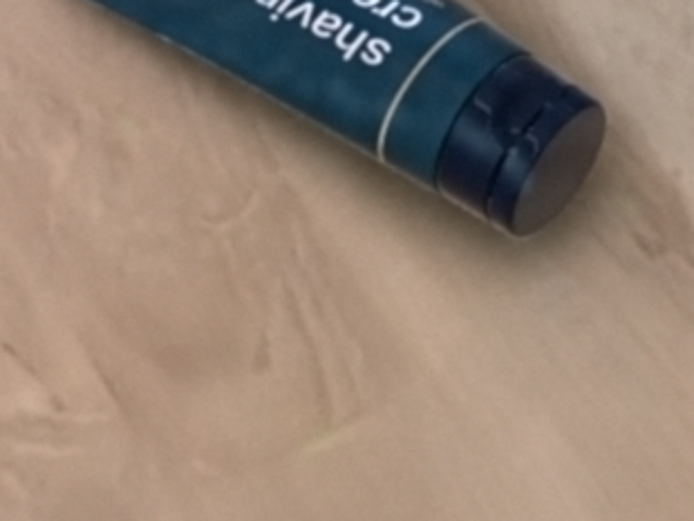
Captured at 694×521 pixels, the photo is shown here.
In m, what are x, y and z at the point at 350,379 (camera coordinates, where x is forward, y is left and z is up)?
(0.435, -0.001, -0.020)

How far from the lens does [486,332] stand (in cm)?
44.0

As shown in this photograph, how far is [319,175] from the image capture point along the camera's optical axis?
45.1cm

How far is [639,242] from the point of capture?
449 mm

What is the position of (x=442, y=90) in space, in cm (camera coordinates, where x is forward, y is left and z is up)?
(42.8, -1.6, 2.9)

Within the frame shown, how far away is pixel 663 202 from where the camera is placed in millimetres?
453

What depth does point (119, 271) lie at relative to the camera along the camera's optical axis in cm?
44.1

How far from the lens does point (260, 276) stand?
44.3 centimetres

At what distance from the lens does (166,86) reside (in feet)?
1.499

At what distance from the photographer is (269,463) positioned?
1.405 ft

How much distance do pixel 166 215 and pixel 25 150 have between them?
0.028 meters

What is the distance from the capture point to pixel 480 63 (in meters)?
0.428

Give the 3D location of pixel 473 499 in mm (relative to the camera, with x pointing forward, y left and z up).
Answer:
(428, -21, -40)
